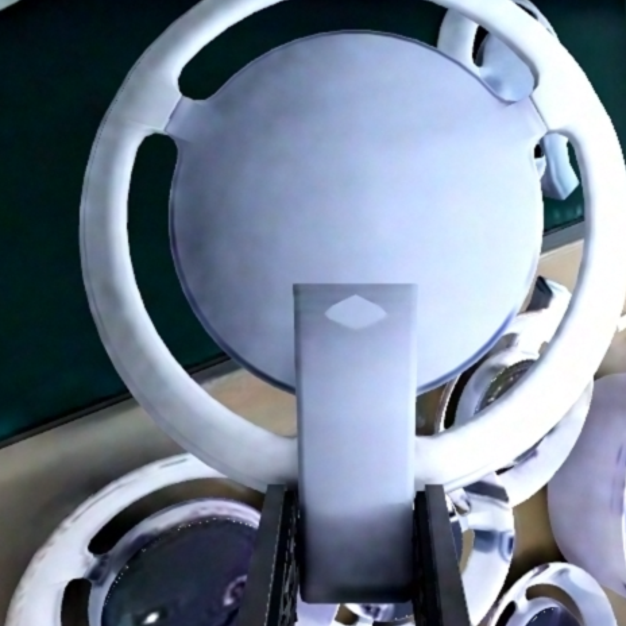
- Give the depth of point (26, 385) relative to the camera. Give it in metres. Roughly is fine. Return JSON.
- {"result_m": 0.22}
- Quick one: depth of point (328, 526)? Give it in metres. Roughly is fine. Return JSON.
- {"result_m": 0.11}
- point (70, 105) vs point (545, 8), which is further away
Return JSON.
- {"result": "point (545, 8)"}
